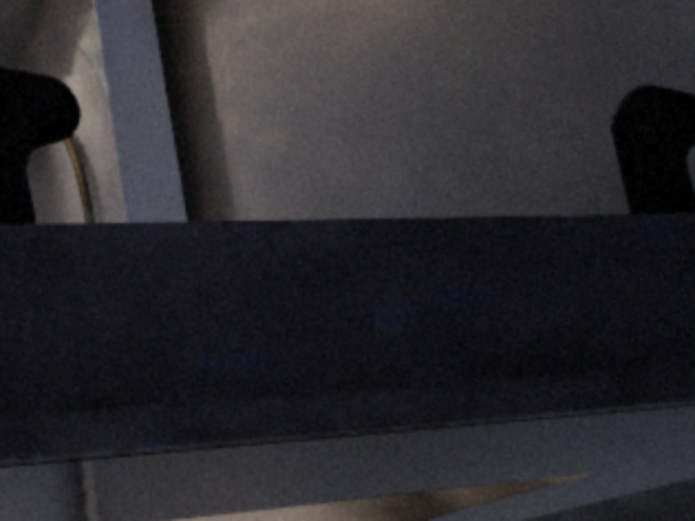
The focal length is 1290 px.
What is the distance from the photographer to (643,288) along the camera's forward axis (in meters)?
0.156

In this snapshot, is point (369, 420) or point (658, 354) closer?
point (369, 420)

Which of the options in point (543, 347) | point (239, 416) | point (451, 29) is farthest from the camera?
point (451, 29)

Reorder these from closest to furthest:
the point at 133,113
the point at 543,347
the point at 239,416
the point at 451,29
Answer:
the point at 239,416
the point at 543,347
the point at 451,29
the point at 133,113

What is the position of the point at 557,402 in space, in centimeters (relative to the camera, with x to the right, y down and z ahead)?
(2.3, 1.6, 14.2)

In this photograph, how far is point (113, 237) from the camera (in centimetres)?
12.9

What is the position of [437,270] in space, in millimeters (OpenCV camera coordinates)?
(10, 1, 144)

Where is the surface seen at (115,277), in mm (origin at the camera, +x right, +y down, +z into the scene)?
(-23, 2, 128)

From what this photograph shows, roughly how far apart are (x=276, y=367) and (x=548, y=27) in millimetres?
233

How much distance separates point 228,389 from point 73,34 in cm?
50.6

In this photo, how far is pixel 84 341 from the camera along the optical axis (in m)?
0.124

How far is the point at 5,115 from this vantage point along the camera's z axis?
140 millimetres

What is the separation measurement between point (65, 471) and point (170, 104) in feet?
1.648

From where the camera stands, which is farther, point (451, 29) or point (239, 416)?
point (451, 29)

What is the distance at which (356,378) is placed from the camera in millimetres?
135

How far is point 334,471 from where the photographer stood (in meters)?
0.160

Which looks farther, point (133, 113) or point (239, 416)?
point (133, 113)

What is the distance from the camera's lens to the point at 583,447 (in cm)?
17.9

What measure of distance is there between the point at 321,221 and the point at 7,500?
0.150ft

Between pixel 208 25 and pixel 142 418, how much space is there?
46.3cm

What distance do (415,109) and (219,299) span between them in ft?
0.929

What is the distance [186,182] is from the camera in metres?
0.598

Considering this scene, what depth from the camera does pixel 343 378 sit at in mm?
135
